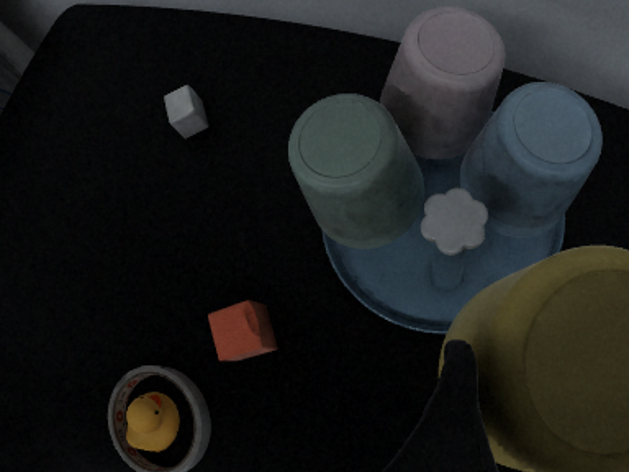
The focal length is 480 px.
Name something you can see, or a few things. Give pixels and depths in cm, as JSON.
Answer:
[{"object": "orange block", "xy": [249, 336], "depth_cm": 32.9}, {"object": "yellow cup", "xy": [572, 400], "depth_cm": 8.7}, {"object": "green cup", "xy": [362, 200], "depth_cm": 24.0}, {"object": "white tape roll", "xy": [199, 408], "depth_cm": 34.0}, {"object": "white block", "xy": [182, 108], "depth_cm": 39.9}, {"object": "yellow toy duck", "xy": [146, 435], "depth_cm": 33.9}]

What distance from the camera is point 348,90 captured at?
0.402 m

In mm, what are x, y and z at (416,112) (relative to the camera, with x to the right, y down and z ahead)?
(57, -71, 266)

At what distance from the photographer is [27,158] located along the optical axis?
0.480m

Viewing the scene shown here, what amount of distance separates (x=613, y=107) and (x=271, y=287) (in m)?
0.322

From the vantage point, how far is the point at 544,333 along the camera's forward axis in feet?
0.304

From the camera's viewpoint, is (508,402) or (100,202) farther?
(100,202)

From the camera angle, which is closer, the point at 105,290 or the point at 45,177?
the point at 105,290

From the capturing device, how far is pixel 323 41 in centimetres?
42.4

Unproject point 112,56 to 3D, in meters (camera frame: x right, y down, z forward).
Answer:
(-0.232, -0.198, 0.488)

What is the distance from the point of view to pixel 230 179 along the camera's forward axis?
15.93 inches

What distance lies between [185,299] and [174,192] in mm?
95

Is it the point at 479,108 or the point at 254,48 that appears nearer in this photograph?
the point at 479,108

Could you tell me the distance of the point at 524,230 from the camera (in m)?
0.268

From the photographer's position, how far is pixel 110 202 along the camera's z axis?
0.431 meters

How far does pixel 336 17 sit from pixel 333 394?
321mm

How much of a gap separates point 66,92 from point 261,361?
380 mm

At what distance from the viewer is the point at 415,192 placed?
0.277m
